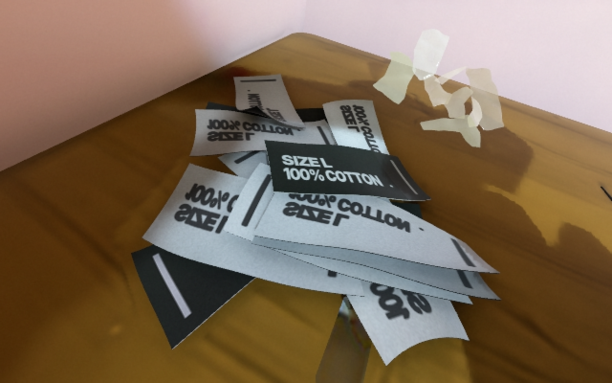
I want to know how far the black tag at [368, 178] is from the camera.
a. 12.6 centimetres
b. 7.6 centimetres
a.
How far is the translucent plastic scraps at [400, 70] located from the black tag at [368, 178]?
a. 16.5 centimetres
b. 9.3 centimetres
a.
For this image, determine the depth of the translucent plastic scraps at [400, 70].
a. 23.5 centimetres
b. 9.3 centimetres
c. 5.8 centimetres
d. 14.7 centimetres
a.
does the camera sit more than 15 centimetres from the spot at pixel [379, 277]
a. Yes
b. No
b.
How far away from the viewer does the spot at pixel [411, 282] sit?
a. 12.9 centimetres
b. 27.0 centimetres
c. 18.6 centimetres
d. 8.9 centimetres
d.
How far from the camera would you say the spot at pixel [237, 288] is?
a. 9.8 centimetres
b. 16.2 centimetres
a.
